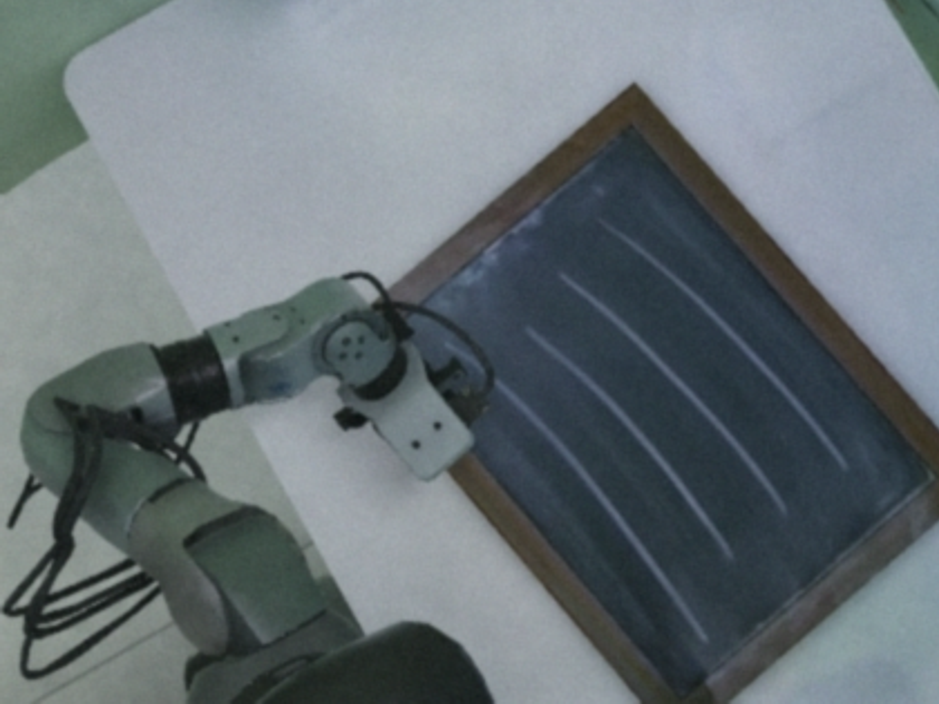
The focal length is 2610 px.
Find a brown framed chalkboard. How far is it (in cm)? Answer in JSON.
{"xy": [645, 512], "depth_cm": 195.0}
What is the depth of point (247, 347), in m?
1.775
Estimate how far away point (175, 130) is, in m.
2.007
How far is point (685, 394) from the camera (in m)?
1.961
